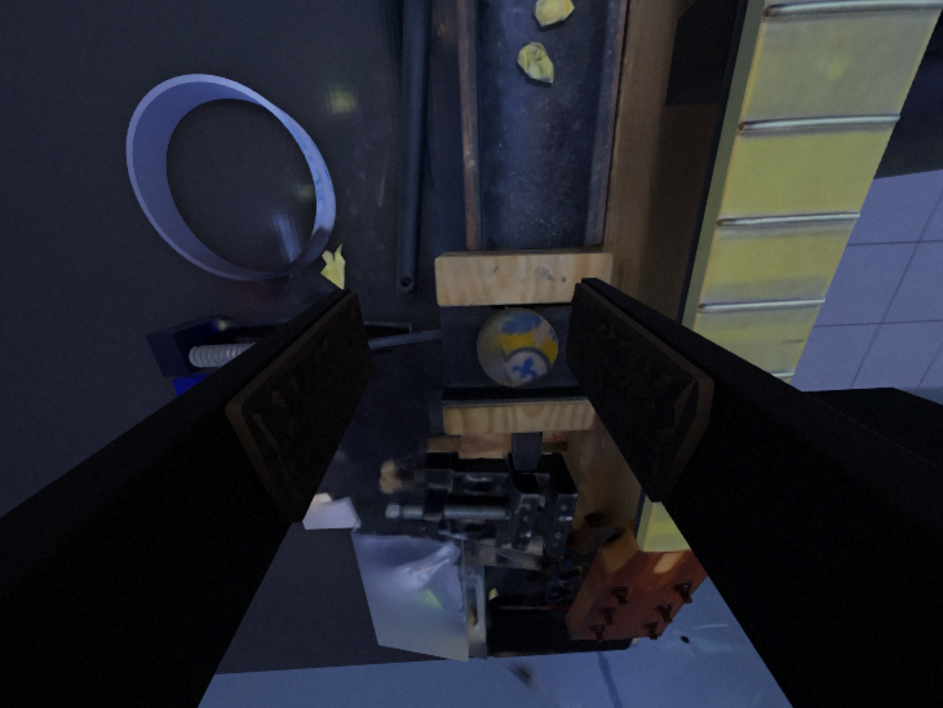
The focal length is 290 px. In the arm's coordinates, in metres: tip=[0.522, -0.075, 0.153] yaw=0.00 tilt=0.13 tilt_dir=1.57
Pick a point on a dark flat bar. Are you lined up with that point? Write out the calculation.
Dark flat bar: at (415, 137)
Going straight down, the gripper lands at: (466, 289)
Gap right in the picture ≈ -0.024 m
Gap up in the picture ≈ 0.076 m
Picture right, in the arm's axes = (cos(yaw), sin(yaw)) = (cos(0.00), sin(0.00)) = (1.000, 0.000)
Picture up, in the arm's axes = (-sin(yaw), cos(yaw)) = (0.000, 1.000)
Move = gap right × picture right + gap up × picture up = -0.024 × (1.000, 0.000) + 0.076 × (0.000, 1.000) = (-0.024, 0.076) m
Goal = tip + move = (0.522, -0.075) + (-0.024, 0.076) = (0.498, 0.001) m
Distance to move = √((-0.024)² + 0.076²) = 0.080 m
Lined up (within 0.02 m)? 0.080 ≥ 0.02, so no
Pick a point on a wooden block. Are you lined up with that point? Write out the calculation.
Wooden block: at (575, 411)
Going straight down, the gripper lands at: (466, 289)
Gap right in the picture ≈ 0.059 m
Gap up in the picture ≈ -0.072 m
Picture right, in the arm's axes = (cos(yaw), sin(yaw)) = (cos(0.00), sin(0.00)) = (1.000, 0.000)
Picture up, in the arm's axes = (-sin(yaw), cos(yaw)) = (0.000, 1.000)
Move = gap right × picture right + gap up × picture up = 0.059 × (1.000, 0.000) + (-0.072) × (0.000, 1.000) = (0.059, -0.072) m
Goal = tip + move = (0.522, -0.075) + (0.059, -0.072) = (0.581, -0.147) m
Distance to move = √(0.059² + (-0.072)²) = 0.093 m
Lined up (within 0.02 m)? 0.093 ≥ 0.02, so no
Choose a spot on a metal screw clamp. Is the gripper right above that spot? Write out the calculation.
Metal screw clamp: at (470, 486)
Going straight down, the gripper lands at: (466, 289)
Gap right in the picture ≈ -0.003 m
Gap up in the picture ≈ -0.143 m
Picture right, in the arm's axes = (cos(yaw), sin(yaw)) = (cos(0.00), sin(0.00)) = (1.000, 0.000)
Picture up, in the arm's axes = (-sin(yaw), cos(yaw)) = (0.000, 1.000)
Move = gap right × picture right + gap up × picture up = -0.003 × (1.000, 0.000) + (-0.143) × (0.000, 1.000) = (-0.003, -0.143) m
Goal = tip + move = (0.522, -0.075) + (-0.003, -0.143) = (0.519, -0.218) m
Distance to move = √((-0.003)² + (-0.143)²) = 0.143 m
Lined up (within 0.02 m)? 0.143 ≥ 0.02, so no
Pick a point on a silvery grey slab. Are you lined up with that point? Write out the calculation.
Silvery grey slab: at (419, 597)
Going straight down, the gripper lands at: (466, 289)
Gap right in the picture ≈ -0.055 m
Gap up in the picture ≈ -0.281 m
Picture right, in the arm's axes = (cos(yaw), sin(yaw)) = (cos(0.00), sin(0.00)) = (1.000, 0.000)
Picture up, in the arm's axes = (-sin(yaw), cos(yaw)) = (0.000, 1.000)
Move = gap right × picture right + gap up × picture up = -0.055 × (1.000, 0.000) + (-0.281) × (0.000, 1.000) = (-0.055, -0.281) m
Goal = tip + move = (0.522, -0.075) + (-0.055, -0.281) = (0.467, -0.356) m
Distance to move = √((-0.055)² + (-0.281)²) = 0.286 m
Lined up (within 0.02 m)? 0.286 ≥ 0.02, so no
